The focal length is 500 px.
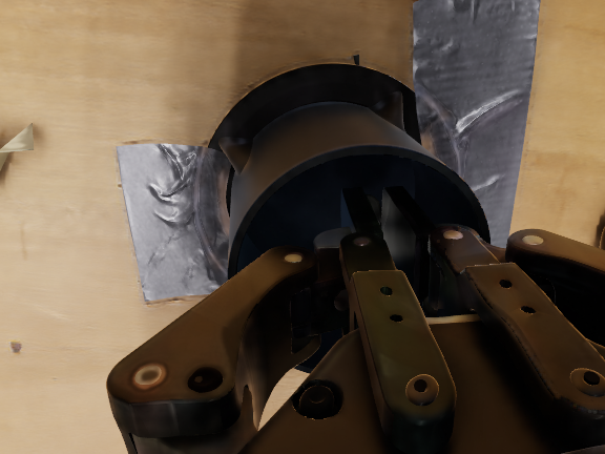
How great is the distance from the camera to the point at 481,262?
0.12 m

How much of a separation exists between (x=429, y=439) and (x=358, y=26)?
153 mm

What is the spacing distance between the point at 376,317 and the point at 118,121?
140 mm

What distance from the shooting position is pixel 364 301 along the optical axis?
97mm

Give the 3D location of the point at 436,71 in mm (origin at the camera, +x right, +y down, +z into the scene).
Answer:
(52, -60, 194)

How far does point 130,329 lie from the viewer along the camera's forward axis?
227 millimetres

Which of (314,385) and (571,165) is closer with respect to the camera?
(314,385)

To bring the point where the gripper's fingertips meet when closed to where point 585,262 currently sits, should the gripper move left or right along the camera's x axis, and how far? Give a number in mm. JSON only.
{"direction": "right", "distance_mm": 39}

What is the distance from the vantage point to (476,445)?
0.07 meters

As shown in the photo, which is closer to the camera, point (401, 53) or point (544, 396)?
point (544, 396)

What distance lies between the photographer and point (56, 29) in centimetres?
17.4

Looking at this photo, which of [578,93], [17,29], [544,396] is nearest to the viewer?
[544,396]

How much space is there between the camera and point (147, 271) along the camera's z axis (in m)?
0.21

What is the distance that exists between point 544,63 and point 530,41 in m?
0.01

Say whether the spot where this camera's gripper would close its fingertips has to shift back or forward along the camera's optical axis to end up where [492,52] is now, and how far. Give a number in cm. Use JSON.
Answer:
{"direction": "forward", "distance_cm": 1.9}

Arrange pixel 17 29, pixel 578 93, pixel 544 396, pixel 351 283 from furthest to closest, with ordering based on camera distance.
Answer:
pixel 578 93 > pixel 17 29 > pixel 351 283 > pixel 544 396

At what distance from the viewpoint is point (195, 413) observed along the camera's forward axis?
0.08m

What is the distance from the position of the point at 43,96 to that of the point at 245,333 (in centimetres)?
13.8

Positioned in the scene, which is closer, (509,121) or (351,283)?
(351,283)

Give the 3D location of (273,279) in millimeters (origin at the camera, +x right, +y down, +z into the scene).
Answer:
(-7, 12, 112)

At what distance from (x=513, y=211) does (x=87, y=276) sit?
18.9 cm

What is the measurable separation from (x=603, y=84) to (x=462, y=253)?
0.13m

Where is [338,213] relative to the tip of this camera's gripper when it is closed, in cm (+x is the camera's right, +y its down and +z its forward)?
(-0.9, -0.1, 3.7)

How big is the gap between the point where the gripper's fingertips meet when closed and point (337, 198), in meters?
0.04

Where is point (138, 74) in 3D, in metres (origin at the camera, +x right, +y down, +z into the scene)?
(-0.061, -0.056, 0.183)

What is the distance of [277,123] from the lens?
18.2cm

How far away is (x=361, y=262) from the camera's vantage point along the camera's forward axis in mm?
117
